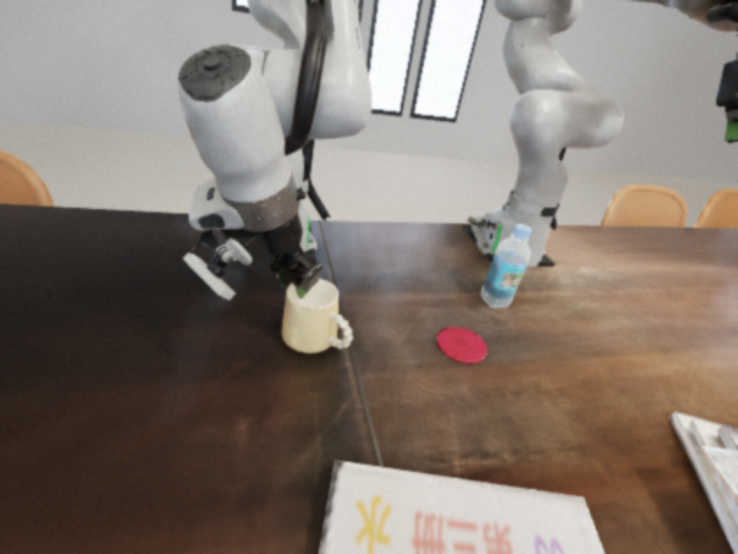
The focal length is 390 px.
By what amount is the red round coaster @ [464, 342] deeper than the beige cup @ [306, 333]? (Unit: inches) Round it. 4in.
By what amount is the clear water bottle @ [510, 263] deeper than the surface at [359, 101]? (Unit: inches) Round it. 12in.
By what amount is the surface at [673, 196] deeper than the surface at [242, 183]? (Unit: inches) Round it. 50in.
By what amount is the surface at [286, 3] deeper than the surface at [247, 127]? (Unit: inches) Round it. 10in.
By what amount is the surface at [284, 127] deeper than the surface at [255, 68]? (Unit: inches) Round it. 3in.
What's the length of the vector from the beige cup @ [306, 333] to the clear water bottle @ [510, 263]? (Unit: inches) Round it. 16in.
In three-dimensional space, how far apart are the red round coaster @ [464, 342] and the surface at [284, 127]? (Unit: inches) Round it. 18in.
